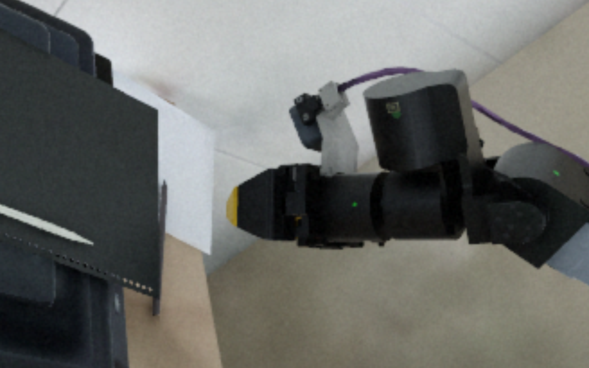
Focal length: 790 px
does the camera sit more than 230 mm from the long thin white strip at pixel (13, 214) Yes.
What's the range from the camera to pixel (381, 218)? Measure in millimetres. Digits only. 643
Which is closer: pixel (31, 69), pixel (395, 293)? pixel (31, 69)
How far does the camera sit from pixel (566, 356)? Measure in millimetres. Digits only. 946
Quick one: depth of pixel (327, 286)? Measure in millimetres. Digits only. 1240
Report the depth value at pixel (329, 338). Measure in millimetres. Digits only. 1205
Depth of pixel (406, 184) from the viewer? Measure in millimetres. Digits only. 622
